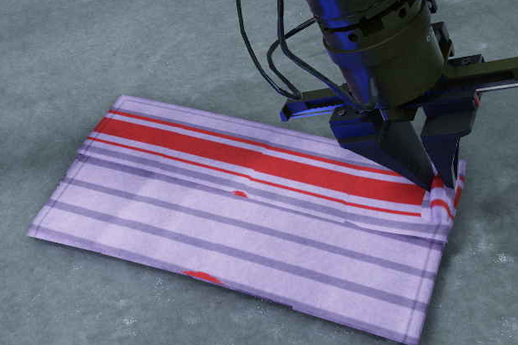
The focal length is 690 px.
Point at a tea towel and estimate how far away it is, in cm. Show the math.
Pixel: (345, 225)
Endpoints: (78, 149), (442, 254)
Size in the image = √((442 − 78)² + (254 − 149)²) = 379 px
Actual size ≈ 28.7 cm
Depth = focal length × actual size / size in the image = 690 × 28.7 / 379 = 52.3 cm
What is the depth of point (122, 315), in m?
0.468
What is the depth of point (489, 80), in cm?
39.3
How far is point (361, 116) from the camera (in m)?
0.430
